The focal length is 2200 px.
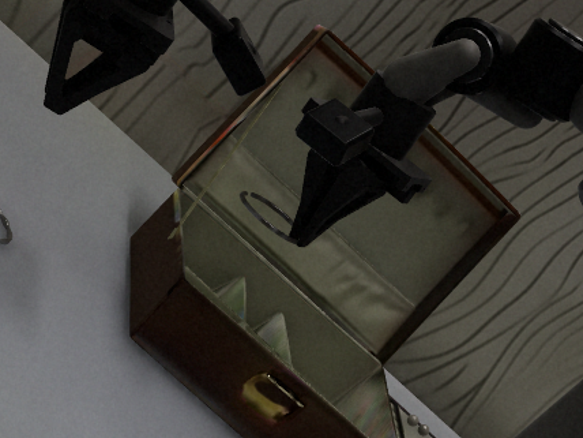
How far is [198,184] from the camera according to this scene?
1787 mm

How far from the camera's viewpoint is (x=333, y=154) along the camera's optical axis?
1597 millimetres

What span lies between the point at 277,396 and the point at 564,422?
1.308 ft

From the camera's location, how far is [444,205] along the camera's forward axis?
72.64 inches

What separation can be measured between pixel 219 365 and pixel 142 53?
0.271 meters

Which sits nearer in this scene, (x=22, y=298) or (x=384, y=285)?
(x=22, y=298)

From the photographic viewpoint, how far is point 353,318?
72.45 inches

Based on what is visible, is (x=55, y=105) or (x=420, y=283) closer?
(x=55, y=105)

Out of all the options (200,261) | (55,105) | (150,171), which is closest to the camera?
(55,105)

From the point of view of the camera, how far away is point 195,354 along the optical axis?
1632mm

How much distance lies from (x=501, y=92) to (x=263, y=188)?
0.813ft

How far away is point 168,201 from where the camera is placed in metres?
1.761

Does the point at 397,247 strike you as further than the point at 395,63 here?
Yes

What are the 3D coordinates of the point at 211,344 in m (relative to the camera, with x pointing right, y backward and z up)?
(-0.059, -1.631, -0.093)

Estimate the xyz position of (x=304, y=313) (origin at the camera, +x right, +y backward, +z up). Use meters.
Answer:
(0.011, -1.810, -0.077)

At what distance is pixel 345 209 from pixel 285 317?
136 mm

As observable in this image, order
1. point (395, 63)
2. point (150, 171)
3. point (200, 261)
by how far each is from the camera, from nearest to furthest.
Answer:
point (395, 63) < point (200, 261) < point (150, 171)

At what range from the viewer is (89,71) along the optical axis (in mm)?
1540

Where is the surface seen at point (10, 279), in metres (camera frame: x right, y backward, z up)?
(-0.195, -1.531, -0.042)

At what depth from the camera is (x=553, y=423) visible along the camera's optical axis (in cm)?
129.6

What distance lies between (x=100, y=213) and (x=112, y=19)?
278mm

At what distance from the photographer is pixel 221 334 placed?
162.8cm

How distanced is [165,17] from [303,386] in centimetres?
31.6
